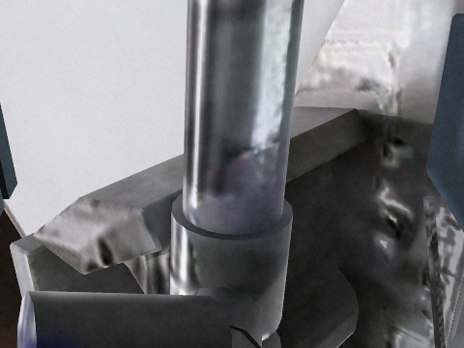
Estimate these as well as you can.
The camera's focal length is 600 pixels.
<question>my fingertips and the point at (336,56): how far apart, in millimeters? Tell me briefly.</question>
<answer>55 millimeters, roughly.</answer>
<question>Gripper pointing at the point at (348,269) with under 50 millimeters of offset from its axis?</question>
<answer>No</answer>
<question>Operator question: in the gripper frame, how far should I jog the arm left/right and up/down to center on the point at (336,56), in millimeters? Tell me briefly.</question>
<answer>The gripper should go 25 millimeters right and 11 millimeters down.</answer>
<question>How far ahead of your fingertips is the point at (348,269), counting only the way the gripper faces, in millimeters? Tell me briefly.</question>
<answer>41 millimeters.</answer>
